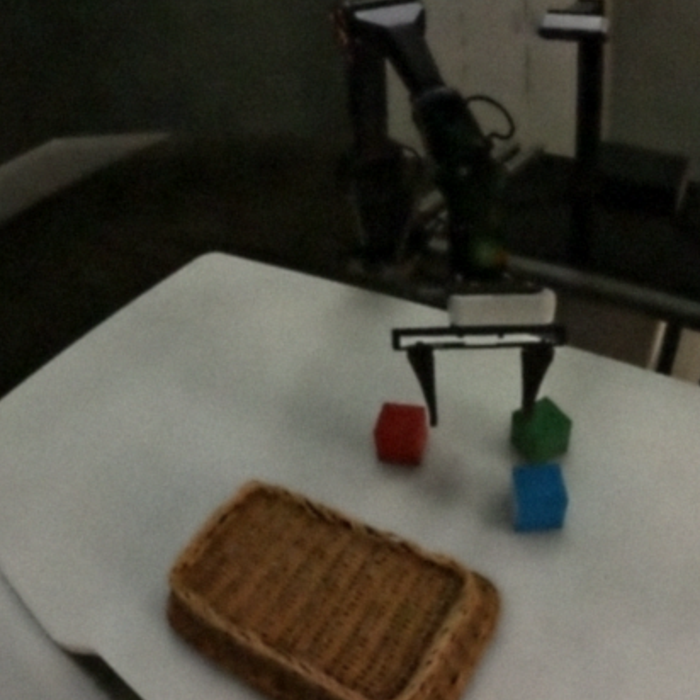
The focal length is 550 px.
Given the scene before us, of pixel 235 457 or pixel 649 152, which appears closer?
pixel 235 457

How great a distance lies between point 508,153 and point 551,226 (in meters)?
0.426

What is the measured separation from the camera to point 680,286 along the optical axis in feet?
2.510

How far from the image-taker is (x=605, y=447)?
58.9 centimetres

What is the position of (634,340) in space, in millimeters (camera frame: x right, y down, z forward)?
(571, -20, 1014)

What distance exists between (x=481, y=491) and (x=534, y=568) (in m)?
0.109

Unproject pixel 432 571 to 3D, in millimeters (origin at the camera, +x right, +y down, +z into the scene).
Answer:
(68, 188, 442)

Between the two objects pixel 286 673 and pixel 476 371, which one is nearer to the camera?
pixel 286 673

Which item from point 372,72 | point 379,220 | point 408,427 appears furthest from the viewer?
point 379,220

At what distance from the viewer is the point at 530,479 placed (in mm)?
515

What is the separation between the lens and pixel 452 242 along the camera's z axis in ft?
1.630

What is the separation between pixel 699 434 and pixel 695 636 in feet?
0.882

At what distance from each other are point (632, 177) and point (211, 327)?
841mm

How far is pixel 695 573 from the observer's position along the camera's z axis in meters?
0.440

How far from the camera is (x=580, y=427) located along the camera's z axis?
0.621 metres

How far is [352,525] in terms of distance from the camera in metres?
0.484

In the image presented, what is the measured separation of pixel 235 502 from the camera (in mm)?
525
